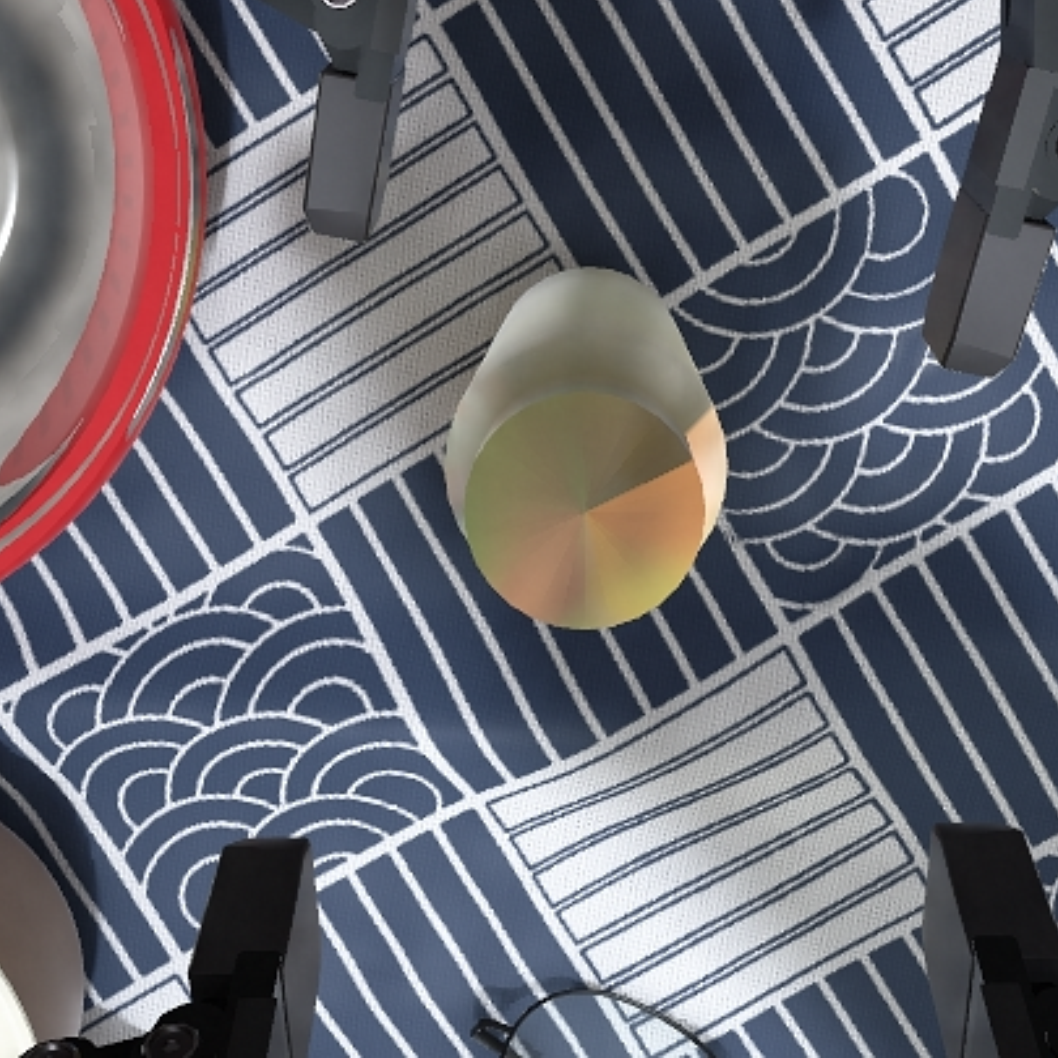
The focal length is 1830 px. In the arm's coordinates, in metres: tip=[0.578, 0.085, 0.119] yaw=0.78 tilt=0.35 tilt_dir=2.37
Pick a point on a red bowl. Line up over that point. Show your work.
Red bowl: pixel (103, 372)
Where the gripper would land: (607, 492)
Error right in the picture ≈ -0.094 m
Error up in the picture ≈ 0.033 m
Picture right, in the arm's axes = (cos(yaw), sin(yaw)) = (cos(0.78), sin(0.78)) = (0.711, 0.703)
Picture up, in the arm's axes = (-sin(yaw), cos(yaw)) = (-0.703, 0.711)
Move = error right × picture right + error up × picture up = -0.094 × (0.711, 0.703) + 0.033 × (-0.703, 0.711) = (-0.090, -0.043) m
Goal = tip + move = (0.578, 0.085) + (-0.090, -0.043) = (0.488, 0.042) m
Distance to move = √((-0.090)² + (-0.043)²) = 0.100 m
Lined up before moving (within 0.02 m)? 0.100 ≥ 0.02, so no
